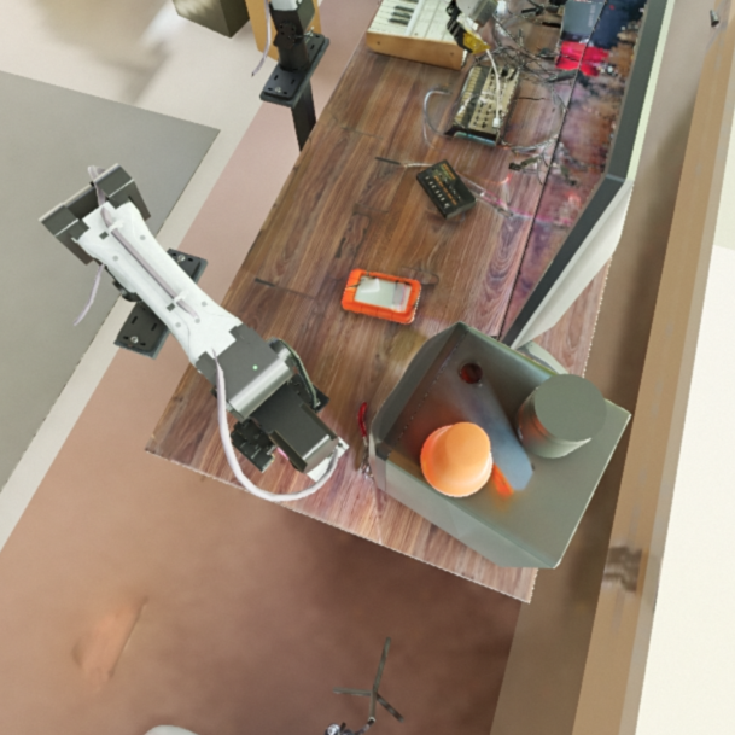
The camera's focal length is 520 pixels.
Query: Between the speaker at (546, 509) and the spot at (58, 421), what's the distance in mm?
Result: approximately 1658 millimeters
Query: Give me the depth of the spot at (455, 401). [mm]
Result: approximately 572 millimeters
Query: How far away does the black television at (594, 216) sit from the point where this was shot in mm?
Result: approximately 478 millimeters
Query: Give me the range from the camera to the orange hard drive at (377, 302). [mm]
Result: approximately 909 millimeters
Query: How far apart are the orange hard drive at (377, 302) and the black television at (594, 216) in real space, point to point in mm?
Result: approximately 473 millimeters
